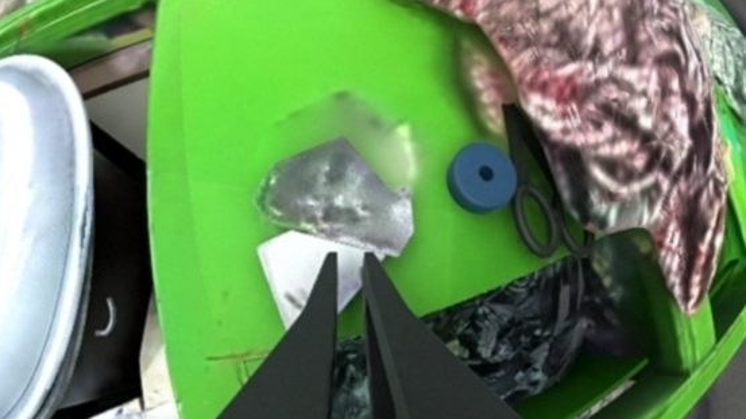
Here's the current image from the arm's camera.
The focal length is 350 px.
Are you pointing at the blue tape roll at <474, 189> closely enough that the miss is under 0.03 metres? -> Nope.
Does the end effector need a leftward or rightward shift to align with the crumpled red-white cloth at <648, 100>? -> Going by the photo, right.
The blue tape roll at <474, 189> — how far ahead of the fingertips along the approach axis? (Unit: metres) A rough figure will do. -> About 0.03 metres, forward only.
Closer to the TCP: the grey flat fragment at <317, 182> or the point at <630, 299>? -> That's the grey flat fragment at <317, 182>.
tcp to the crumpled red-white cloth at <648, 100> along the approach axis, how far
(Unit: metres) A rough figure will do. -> Around 0.03 metres to go.
